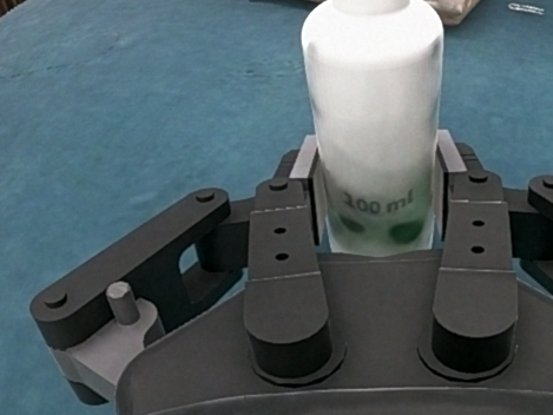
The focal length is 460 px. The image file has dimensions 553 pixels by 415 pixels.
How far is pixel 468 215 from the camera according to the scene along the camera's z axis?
0.279 feet

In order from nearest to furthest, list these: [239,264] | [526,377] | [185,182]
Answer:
[526,377]
[239,264]
[185,182]

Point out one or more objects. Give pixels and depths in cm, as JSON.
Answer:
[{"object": "white bottle", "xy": [379, 85], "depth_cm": 10.2}]

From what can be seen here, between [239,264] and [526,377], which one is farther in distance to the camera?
[239,264]

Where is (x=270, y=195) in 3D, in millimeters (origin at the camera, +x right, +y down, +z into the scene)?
(-1, -3, 116)

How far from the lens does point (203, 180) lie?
22.4 centimetres

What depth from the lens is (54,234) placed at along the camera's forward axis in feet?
0.707

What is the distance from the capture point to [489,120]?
0.216 meters

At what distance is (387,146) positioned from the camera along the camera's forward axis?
0.116 m

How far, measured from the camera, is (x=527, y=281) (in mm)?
155

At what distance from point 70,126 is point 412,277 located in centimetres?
25.8

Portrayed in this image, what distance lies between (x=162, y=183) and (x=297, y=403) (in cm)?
20.6

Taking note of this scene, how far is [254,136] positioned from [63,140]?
125mm

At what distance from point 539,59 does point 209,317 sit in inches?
10.33

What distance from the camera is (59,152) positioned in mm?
260

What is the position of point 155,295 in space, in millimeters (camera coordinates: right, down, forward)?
(-27, 20, 99)

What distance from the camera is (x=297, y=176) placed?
12.6cm
